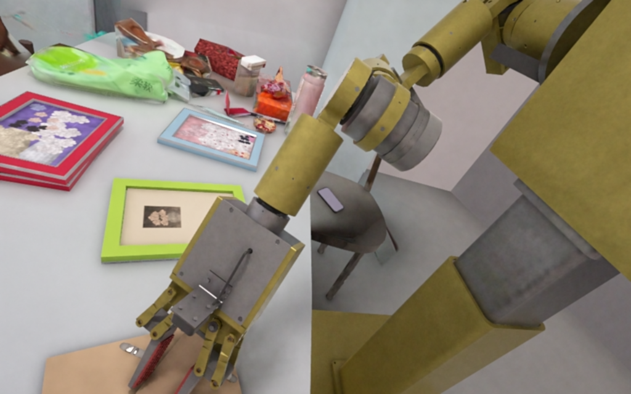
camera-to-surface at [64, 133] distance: 535 mm
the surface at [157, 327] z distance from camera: 293 mm
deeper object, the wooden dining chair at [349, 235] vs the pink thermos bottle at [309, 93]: the wooden dining chair
